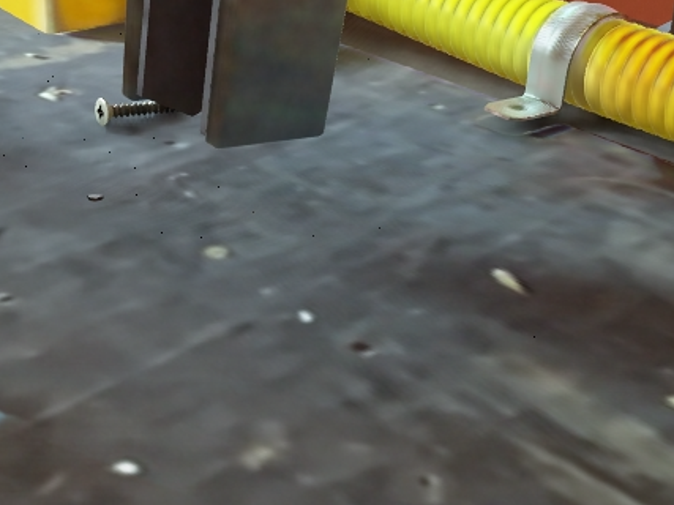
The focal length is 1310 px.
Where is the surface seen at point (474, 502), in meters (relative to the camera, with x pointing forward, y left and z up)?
(0.196, -0.020, -0.037)

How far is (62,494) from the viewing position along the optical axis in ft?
0.63

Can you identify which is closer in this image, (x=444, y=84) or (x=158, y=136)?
(x=158, y=136)

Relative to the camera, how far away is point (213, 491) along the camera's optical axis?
195 millimetres

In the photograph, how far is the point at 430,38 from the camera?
36.6cm

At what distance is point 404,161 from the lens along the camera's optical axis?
31.1cm

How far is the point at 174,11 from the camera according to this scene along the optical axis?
0.825 feet

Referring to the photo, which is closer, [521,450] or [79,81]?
[521,450]

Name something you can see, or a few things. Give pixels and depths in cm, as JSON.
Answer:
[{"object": "yellow conduit", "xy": [439, 16], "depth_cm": 35.9}]

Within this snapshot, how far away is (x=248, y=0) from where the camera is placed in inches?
8.88

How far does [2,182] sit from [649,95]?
0.502 feet

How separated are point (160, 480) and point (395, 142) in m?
0.14

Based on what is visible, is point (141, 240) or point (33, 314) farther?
point (141, 240)

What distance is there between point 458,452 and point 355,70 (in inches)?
7.11

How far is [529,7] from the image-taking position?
0.34 metres

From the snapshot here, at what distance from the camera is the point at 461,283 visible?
258mm

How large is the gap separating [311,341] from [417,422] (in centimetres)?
3.0

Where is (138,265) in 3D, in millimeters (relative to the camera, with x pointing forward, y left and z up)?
(258, 39, -3)
